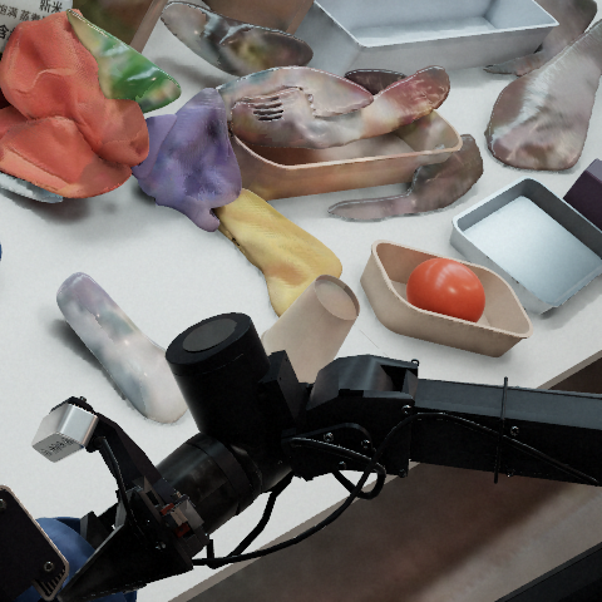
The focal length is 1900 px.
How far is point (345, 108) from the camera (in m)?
2.11
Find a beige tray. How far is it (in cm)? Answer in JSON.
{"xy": [489, 337], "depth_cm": 199.3}
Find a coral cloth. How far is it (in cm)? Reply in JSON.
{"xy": [26, 139], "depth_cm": 181.5}
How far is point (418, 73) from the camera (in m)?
2.31
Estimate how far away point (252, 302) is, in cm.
187.6
